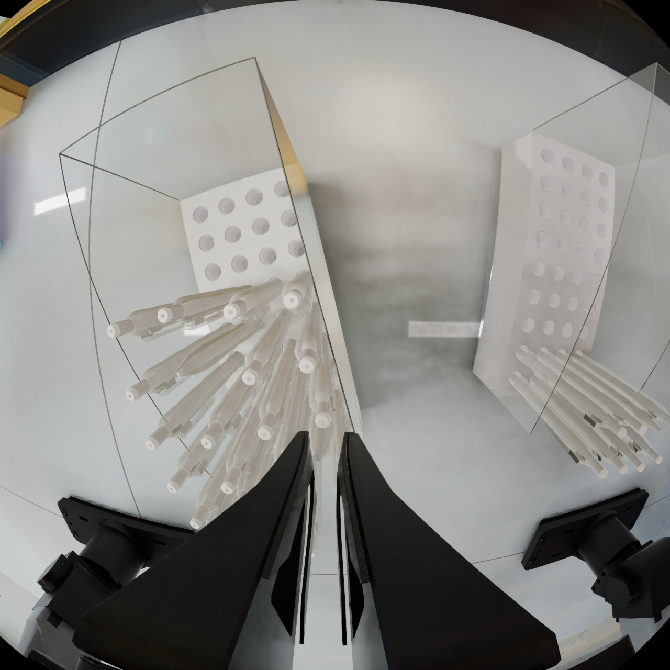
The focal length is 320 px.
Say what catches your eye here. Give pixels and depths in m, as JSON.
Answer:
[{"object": "pen", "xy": [581, 452], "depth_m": 0.111}]

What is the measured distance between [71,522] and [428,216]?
0.499m

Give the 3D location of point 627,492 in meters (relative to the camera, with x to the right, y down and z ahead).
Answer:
(0.378, 0.204, 0.262)

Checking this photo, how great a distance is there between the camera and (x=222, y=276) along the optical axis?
17.7cm

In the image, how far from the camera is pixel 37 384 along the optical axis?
0.241m

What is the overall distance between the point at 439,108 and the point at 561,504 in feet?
1.311

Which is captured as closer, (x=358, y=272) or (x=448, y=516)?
(x=358, y=272)

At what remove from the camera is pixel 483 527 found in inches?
10.37

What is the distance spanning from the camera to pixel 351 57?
185 mm

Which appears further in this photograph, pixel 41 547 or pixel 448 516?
pixel 41 547

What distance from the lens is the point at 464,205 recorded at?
20.8 centimetres

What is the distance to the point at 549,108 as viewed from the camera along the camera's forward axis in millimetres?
187

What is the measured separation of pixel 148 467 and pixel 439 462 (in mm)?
264

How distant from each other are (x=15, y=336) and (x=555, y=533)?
62.2 centimetres

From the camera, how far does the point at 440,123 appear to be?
195mm

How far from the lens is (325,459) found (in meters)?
0.246

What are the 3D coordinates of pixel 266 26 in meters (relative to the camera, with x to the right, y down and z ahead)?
(-0.057, -0.254, 0.177)

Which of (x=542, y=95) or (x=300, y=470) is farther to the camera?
(x=542, y=95)
